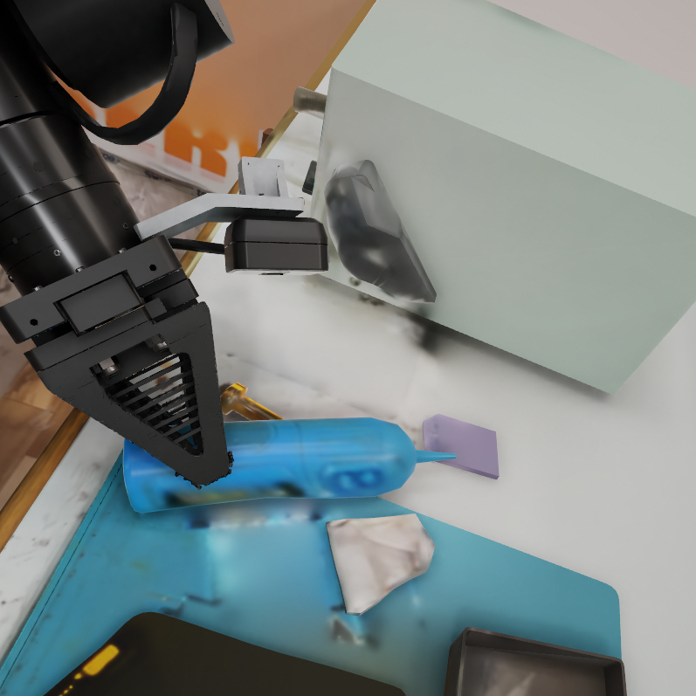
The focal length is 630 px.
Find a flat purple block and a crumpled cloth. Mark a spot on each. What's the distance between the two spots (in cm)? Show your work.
Flat purple block: pixel (481, 458), depth ~ 37.8 cm
Crumpled cloth: pixel (390, 557), depth ~ 31.7 cm
Gap across the image ~ 7.0 cm
Depth gap = 37.8 - 31.7 = 6.1 cm
Distance = sqrt(gap across the image**2 + depth gap**2) = sqrt(7.0**2 + 6.1**2) = 9.3 cm
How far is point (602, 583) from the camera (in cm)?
35.1
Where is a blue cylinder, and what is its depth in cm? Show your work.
Location: (294, 458)
Edges: (286, 419), (292, 497)
Size in the image = sqrt((292 - 286)**2 + (497 - 419)**2) = 78 px
Physical size ~ 3.9 cm
Depth = focal length * physical size / size in the image = 630 * 3.9 / 78 = 31.5 cm
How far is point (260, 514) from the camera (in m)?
0.32
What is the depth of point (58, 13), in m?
0.22
